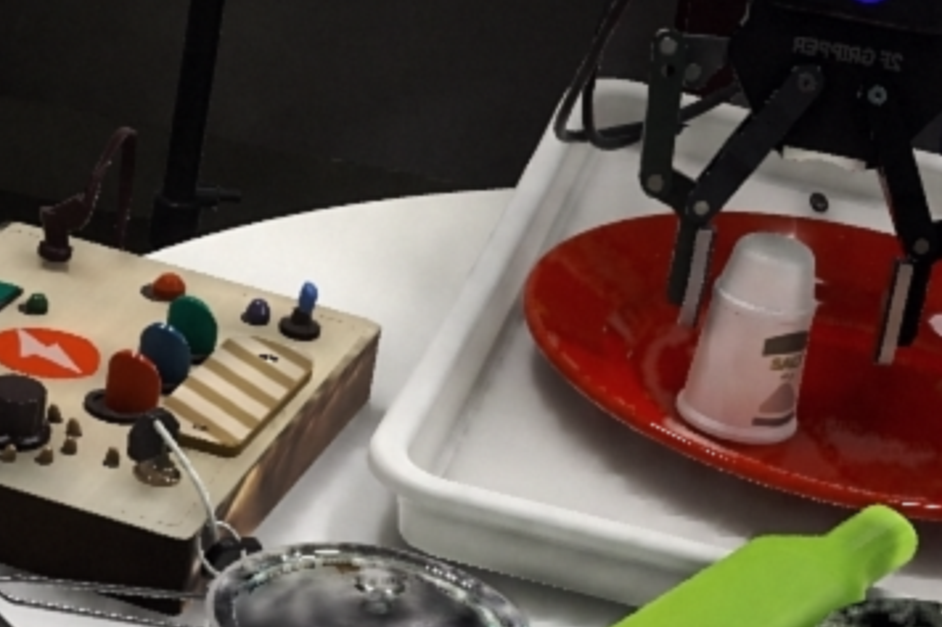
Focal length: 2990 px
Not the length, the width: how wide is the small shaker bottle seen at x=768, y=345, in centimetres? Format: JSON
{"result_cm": 3.9}
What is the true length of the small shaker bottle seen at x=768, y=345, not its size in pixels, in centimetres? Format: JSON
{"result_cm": 5.8}
